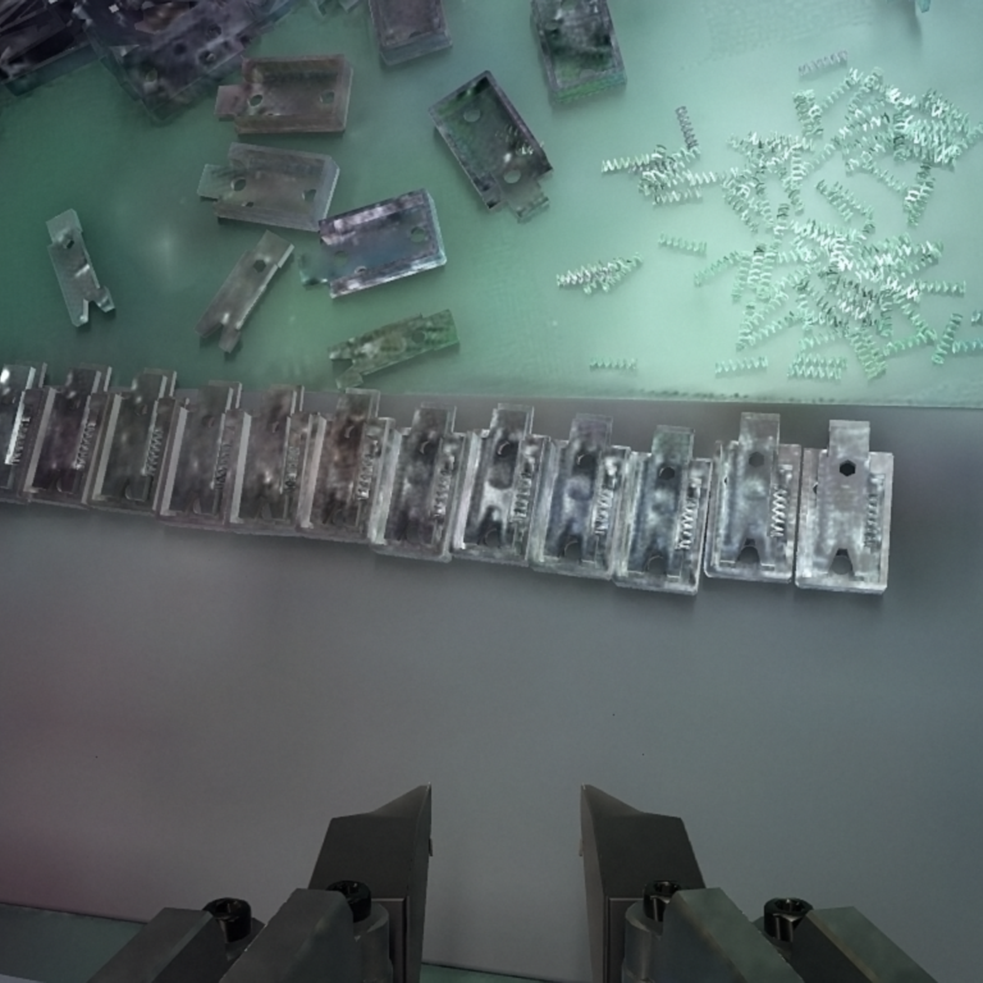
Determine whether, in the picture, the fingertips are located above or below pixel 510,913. above
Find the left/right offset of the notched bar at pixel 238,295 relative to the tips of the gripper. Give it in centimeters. 7 cm to the left
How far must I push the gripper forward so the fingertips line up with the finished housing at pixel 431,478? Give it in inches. ~3 in
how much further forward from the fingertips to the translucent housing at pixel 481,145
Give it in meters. ~0.12 m
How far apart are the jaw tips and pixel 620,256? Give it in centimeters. ~14 cm
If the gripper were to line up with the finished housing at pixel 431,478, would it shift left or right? left
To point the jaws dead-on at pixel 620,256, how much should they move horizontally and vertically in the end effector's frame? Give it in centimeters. 3 cm to the right / 10 cm up
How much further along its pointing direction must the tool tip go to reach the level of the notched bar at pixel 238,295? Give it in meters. ~0.12 m
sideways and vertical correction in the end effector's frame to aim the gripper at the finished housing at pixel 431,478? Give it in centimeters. 2 cm to the left / 5 cm up
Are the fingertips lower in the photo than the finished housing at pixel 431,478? yes
